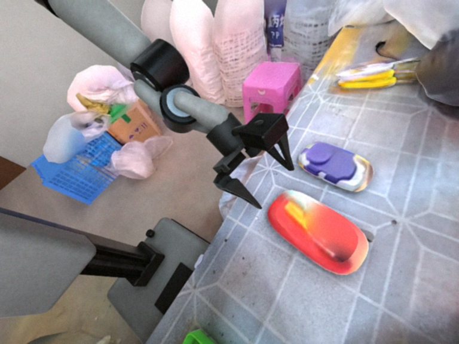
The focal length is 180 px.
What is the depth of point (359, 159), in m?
0.327
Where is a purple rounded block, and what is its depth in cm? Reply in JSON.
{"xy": [334, 168], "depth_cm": 33.0}
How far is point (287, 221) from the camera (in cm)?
30.1
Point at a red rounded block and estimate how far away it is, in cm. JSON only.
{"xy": [346, 255], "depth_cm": 25.5}
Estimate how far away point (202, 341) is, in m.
0.241
